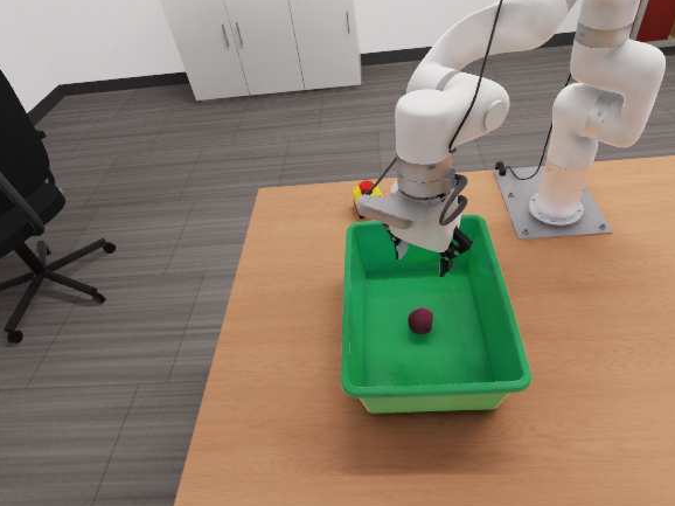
What distance is the fruit seen at (416,321) from the camera at? No need to be exact. Tell me briefly.
I'd estimate 87 centimeters.

How far is pixel (461,305) from where the picture was taken? No need to be exact. Tell me briefly.
Its depth is about 94 centimeters.

How far is pixel (672,369) from the fruit seen at (416,321)? No need to be exact. Tell me briefly.
~46 centimeters

what is distance of pixel (70,429) to the camera
No need to be exact. Tell me briefly.
About 168 centimeters.

Could you work out the distance between pixel (193,254) and pixel (461,305)? No need to be exact. Tell me briefly.
They're about 170 centimeters apart.

Please tell me the depth of pixel (193,254) as seen from the camera. No need to be exact. Tell me briefly.
Roughly 231 centimeters.

distance camera pixel (617,200)
No need to be exact. Tell me briefly.
Pixel (617,200) sits about 112 centimeters away.

Compare pixel (383,212) with pixel (342,463): which one is closer to the camera? Tell me briefly.
It looks like pixel (383,212) is nearer.

